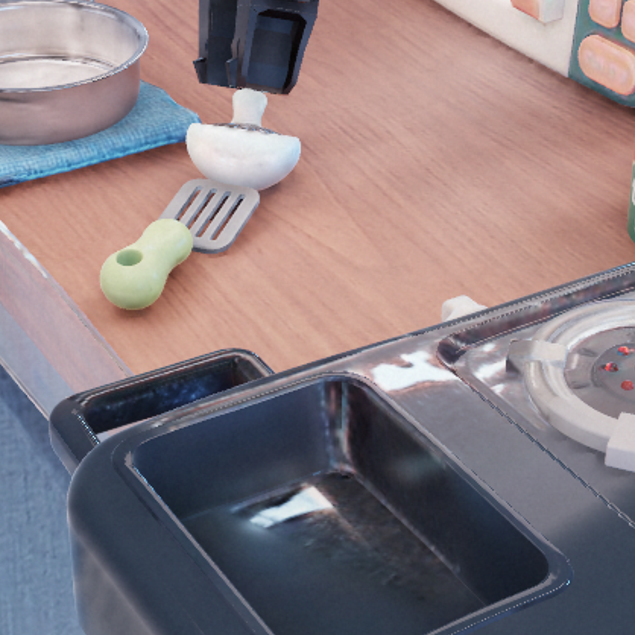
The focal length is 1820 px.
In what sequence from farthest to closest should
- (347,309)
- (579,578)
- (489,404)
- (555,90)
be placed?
(555,90), (347,309), (489,404), (579,578)

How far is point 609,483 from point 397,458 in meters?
0.06

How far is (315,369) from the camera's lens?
53.9 centimetres

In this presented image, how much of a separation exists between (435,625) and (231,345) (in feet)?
0.56

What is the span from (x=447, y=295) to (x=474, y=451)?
0.16m

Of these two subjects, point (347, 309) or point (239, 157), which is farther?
point (239, 157)

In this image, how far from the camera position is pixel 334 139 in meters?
0.77

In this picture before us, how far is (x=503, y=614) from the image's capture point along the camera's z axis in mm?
446

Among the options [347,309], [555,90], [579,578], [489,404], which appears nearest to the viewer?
[579,578]

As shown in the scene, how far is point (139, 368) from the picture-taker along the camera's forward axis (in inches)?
24.45

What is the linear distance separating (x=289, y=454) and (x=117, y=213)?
20.6 cm

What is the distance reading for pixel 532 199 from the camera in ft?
2.38

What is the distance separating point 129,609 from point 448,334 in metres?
0.14

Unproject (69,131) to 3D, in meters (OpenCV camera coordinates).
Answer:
(-0.100, -0.075, 0.738)

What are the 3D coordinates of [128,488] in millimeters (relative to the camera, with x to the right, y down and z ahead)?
(-51, 46, 491)

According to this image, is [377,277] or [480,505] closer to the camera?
[480,505]

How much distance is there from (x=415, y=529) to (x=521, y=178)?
253mm

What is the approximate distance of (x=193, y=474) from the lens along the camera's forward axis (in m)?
0.52

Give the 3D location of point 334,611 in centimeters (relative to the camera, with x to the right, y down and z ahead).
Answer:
(0.5, 8.0, 49.5)

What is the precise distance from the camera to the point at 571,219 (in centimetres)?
71.1

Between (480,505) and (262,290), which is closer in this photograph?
(480,505)

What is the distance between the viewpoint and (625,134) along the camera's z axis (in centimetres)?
77.5

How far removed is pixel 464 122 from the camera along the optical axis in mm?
784
